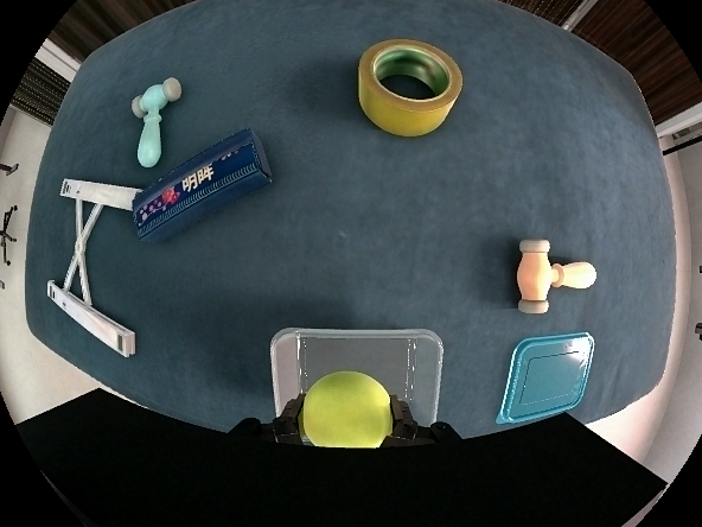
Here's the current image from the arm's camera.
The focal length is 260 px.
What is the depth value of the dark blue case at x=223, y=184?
About 219 mm

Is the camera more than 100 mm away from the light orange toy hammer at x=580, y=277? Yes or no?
Yes

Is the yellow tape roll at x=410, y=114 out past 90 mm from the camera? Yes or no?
Yes

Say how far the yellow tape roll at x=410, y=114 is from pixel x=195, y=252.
About 260 mm

